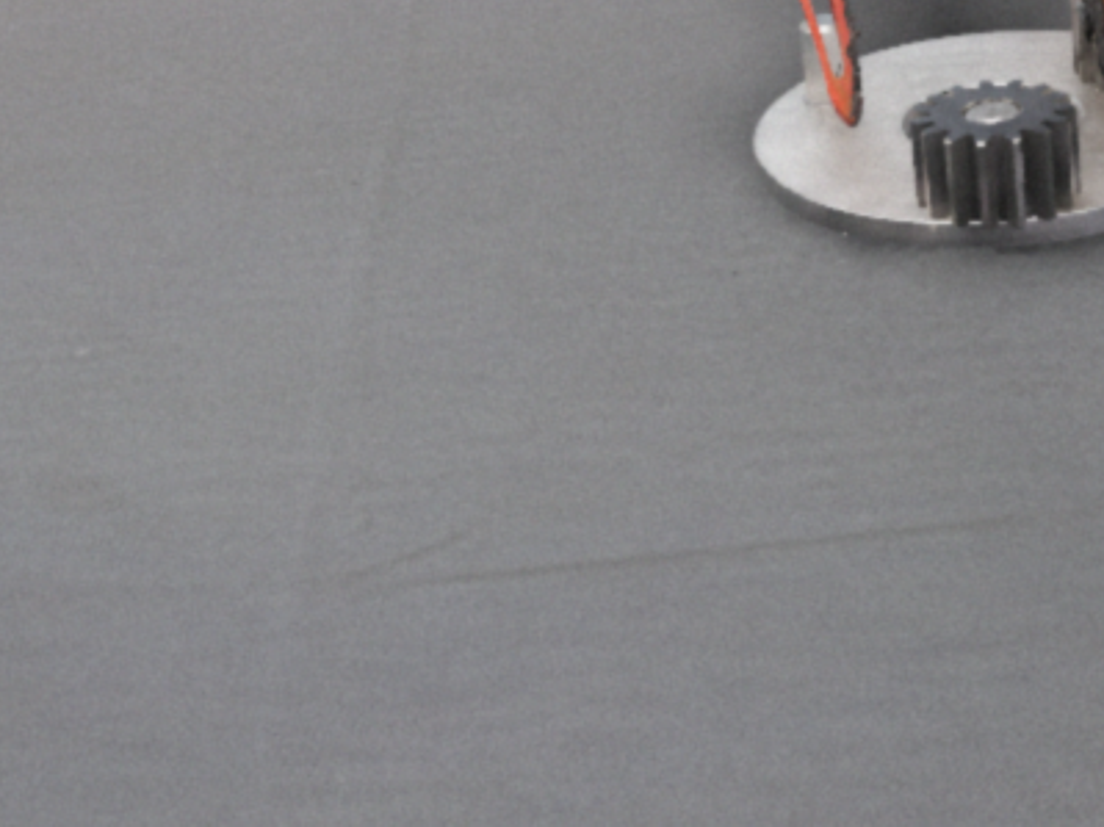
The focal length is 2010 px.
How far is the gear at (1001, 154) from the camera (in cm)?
50.9
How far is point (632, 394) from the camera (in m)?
0.50
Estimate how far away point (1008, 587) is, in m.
0.41
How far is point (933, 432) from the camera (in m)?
0.46
